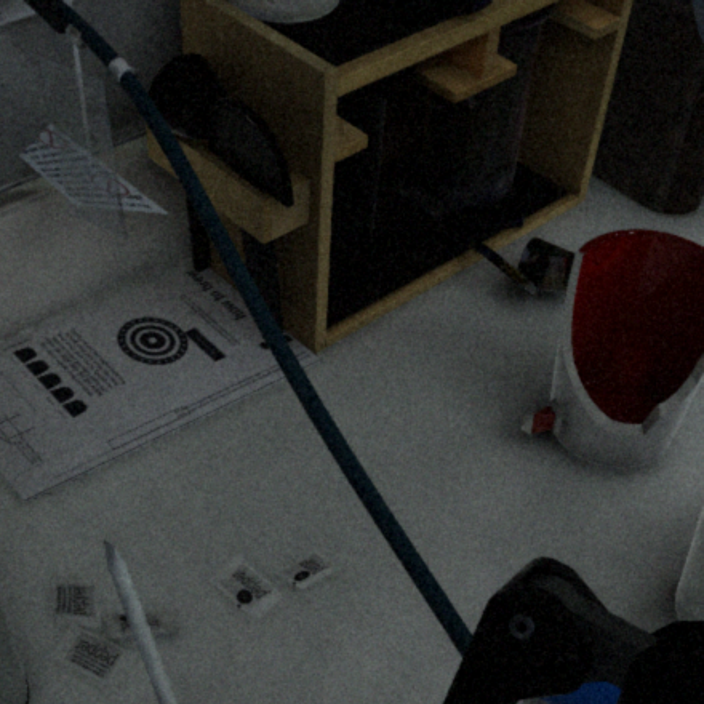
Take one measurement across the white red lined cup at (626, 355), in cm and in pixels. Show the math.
Actual span ≈ 13.4 cm
Opposite edges: (593, 462), (665, 232)
Span in pixels = √((665 - 593)² + (462 - 232)²) = 241 px
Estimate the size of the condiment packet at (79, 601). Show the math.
Actual span ≈ 2.3 cm
Opposite edges: (53, 600), (97, 602)
Span in pixels = √((97 - 53)² + (602 - 600)²) = 44 px
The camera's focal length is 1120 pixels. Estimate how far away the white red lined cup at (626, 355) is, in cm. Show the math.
Depth = focal length × actual span / span in pixels = 1120 × 13.4 / 241 = 62.3 cm
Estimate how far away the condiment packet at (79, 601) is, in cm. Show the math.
Depth = focal length × actual span / span in pixels = 1120 × 2.3 / 44 = 58.5 cm
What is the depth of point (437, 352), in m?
0.71
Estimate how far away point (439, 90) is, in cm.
66.5
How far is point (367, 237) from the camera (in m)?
0.74
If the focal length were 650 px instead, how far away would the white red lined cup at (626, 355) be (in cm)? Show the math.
Depth = focal length × actual span / span in pixels = 650 × 13.4 / 241 = 36.1 cm
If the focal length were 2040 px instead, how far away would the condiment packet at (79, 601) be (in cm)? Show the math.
Depth = focal length × actual span / span in pixels = 2040 × 2.3 / 44 = 106.6 cm
